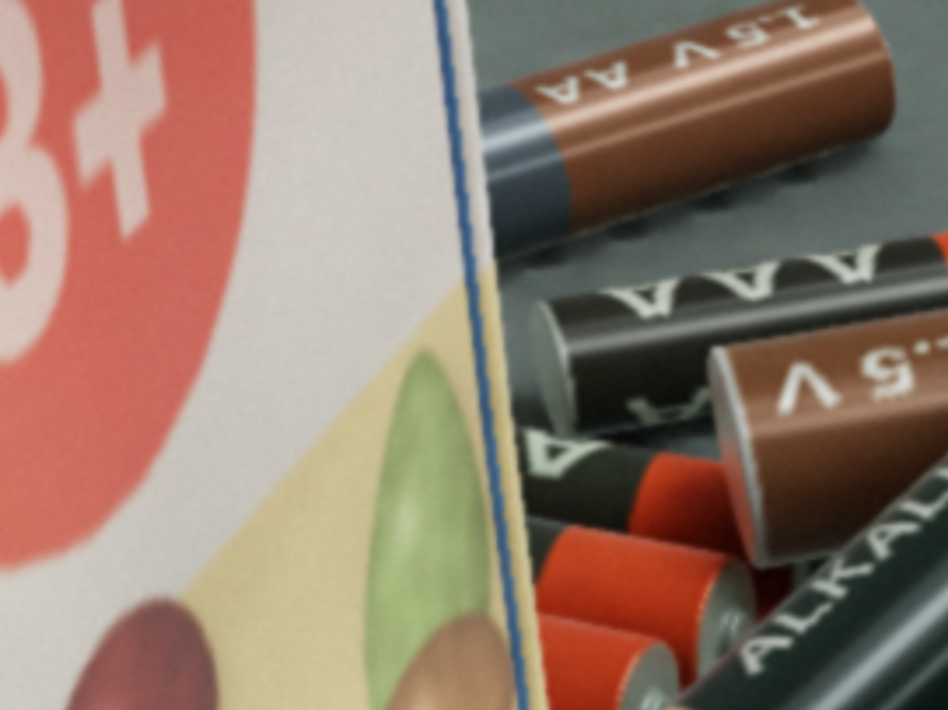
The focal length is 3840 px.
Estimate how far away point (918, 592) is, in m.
0.23
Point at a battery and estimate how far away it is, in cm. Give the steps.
Pixel: (774, 85)
Edges: (654, 35), (704, 195)
Span in pixels = √((704 − 654)² + (195 − 35)²) = 168 px
True span ≈ 1.4 cm
Depth = focal length × true span ÷ span in pixels = 3840 × 1.4 ÷ 168 = 32.0 cm
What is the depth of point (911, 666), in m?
0.22
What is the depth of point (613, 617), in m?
0.25
